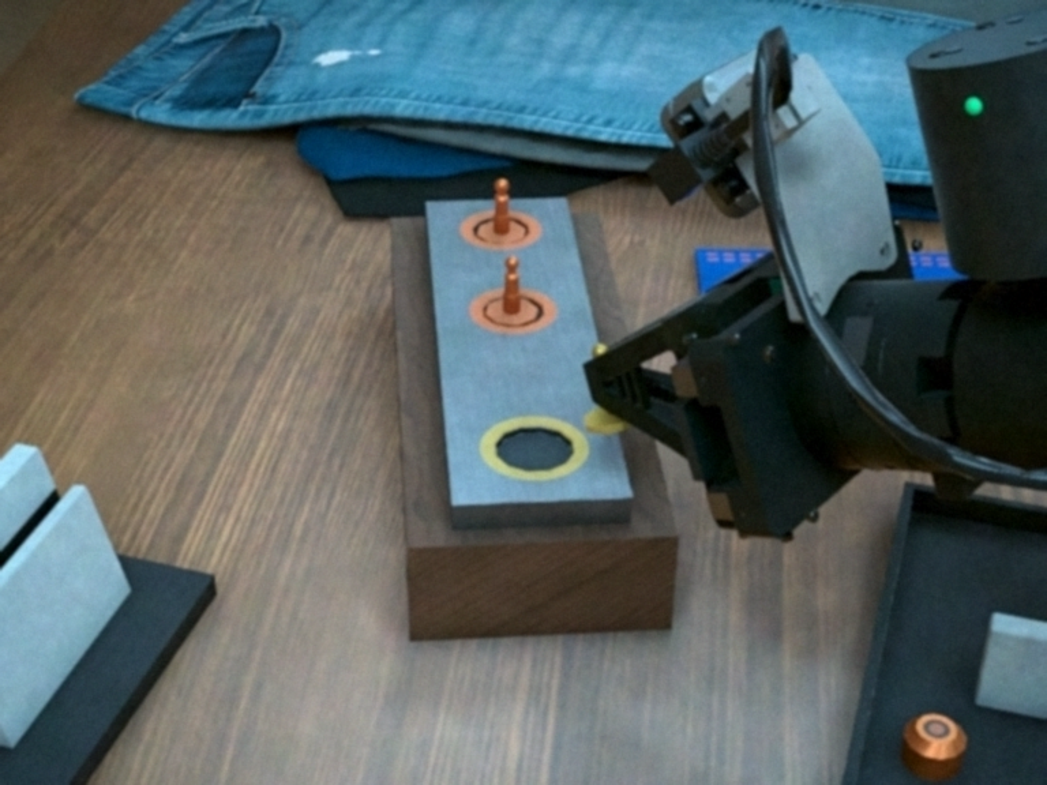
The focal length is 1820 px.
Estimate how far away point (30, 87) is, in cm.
104.7
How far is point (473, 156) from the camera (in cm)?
95.8
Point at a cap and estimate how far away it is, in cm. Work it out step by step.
Location: (927, 739)
Opposite edges: (926, 779), (939, 715)
Span in pixels = √((939 − 926)² + (779 − 715)²) = 65 px
Physical span ≈ 2.1 cm
Distance = focal length × physical span / span in pixels = 1820 × 2.1 / 65 = 58.8 cm
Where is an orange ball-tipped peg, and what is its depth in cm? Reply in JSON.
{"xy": [501, 310], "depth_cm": 74.4}
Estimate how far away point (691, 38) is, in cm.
101.9
